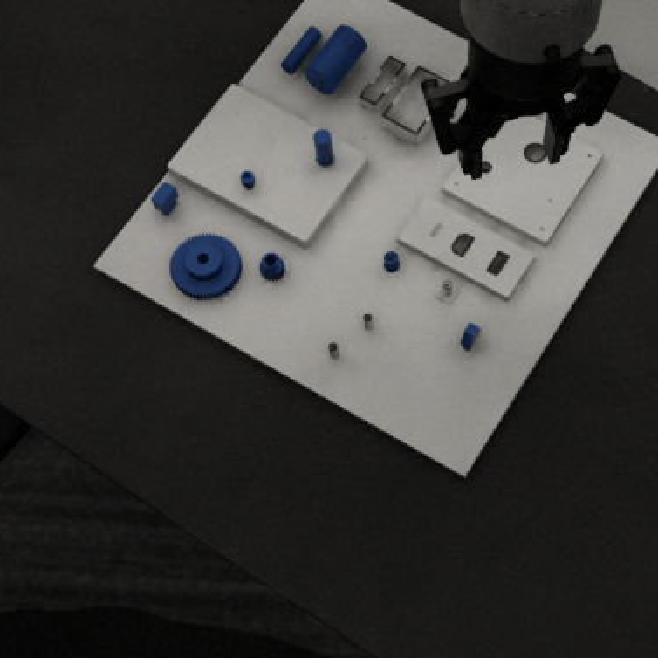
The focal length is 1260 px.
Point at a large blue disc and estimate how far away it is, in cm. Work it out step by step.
Location: (205, 273)
Opposite edges: (169, 267), (242, 267)
Apparent size = 242 - 169 = 73 px
Physical size ≈ 6.4 cm
Depth = focal length × physical size / apparent size = 1260 × 6.4 / 73 = 110.5 cm
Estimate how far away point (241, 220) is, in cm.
114.6
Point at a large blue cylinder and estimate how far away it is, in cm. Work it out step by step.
Location: (346, 53)
Opposite edges: (314, 88), (356, 31)
Apparent size = √((356 - 314)² + (88 - 31)²) = 71 px
Physical size ≈ 6.6 cm
Depth = focal length × physical size / apparent size = 1260 × 6.6 / 71 = 117.1 cm
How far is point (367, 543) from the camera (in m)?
1.05
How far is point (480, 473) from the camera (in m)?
1.07
